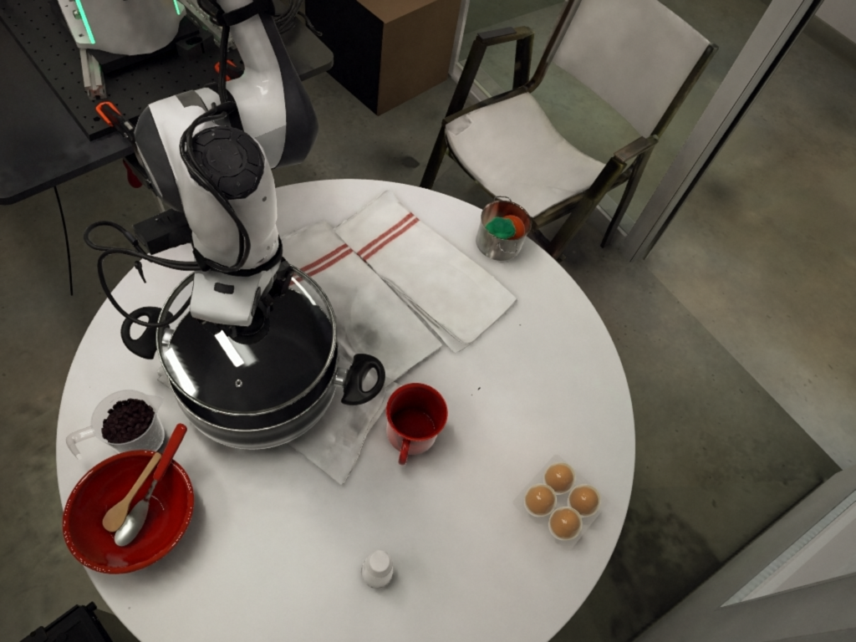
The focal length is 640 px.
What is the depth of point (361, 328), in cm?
107.9
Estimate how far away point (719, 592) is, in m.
1.441
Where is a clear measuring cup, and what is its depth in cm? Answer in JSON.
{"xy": [149, 440], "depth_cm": 89.3}
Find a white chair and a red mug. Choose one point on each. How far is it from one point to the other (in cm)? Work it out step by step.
White chair: pixel (629, 48), depth ≈ 175.0 cm
Red mug: pixel (414, 405), depth ≈ 101.3 cm
Offset in the image plane ≈ 104.4 cm
Depth offset = 175.0 − 101.3 = 73.7 cm
Distance = √(offset in the image plane² + depth offset²) = √(104.4² + 73.7²) = 127.8 cm
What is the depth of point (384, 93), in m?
2.298
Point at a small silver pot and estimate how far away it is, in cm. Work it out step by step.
Location: (491, 247)
Opposite edges: (487, 257), (514, 203)
Size in the image = √((514 − 487)² + (257 − 203)²) = 60 px
True size ≈ 11.2 cm
Distance from the camera = focal length × true size / size in the image = 640 × 11.2 / 60 = 119.5 cm
